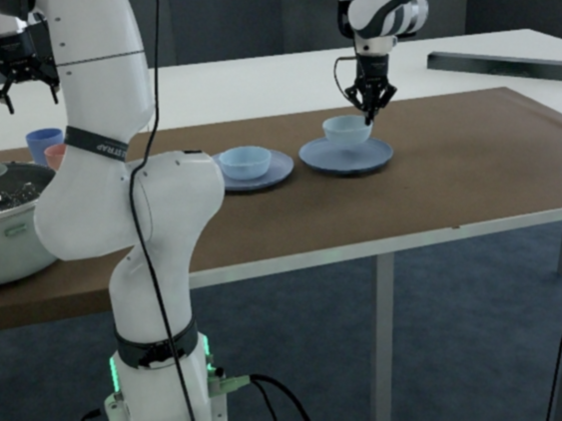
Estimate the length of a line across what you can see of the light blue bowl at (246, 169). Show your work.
True size: about 11.1 cm
Edge pixels: (220, 163), (269, 163)
Size in the image = 269 - 220 = 49 px
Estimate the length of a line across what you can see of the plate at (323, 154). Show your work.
True size: about 22.4 cm
Edge pixels: (299, 155), (392, 155)
Size in the image = 392 - 299 = 93 px
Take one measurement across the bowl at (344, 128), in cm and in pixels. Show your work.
True size: about 11.1 cm
Edge pixels: (324, 130), (371, 130)
Size in the image = 371 - 324 = 47 px
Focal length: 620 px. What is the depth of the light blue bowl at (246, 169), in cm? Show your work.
Depth = focal length * true size / size in the image = 620 * 11.1 / 49 = 140.4 cm
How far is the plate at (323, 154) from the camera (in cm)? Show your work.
Depth = focal length * true size / size in the image = 620 * 22.4 / 93 = 149.3 cm
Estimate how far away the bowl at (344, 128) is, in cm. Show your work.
Depth = focal length * true size / size in the image = 620 * 11.1 / 47 = 146.4 cm
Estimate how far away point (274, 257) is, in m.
1.115
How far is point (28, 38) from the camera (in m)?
1.254
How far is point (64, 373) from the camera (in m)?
1.972
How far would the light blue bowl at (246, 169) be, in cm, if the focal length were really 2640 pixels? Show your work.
Depth = focal length * true size / size in the image = 2640 * 11.1 / 49 = 598.0 cm
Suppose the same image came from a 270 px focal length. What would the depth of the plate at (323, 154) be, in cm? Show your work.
Depth = focal length * true size / size in the image = 270 * 22.4 / 93 = 65.0 cm
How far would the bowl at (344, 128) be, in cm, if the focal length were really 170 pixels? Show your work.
Depth = focal length * true size / size in the image = 170 * 11.1 / 47 = 40.1 cm
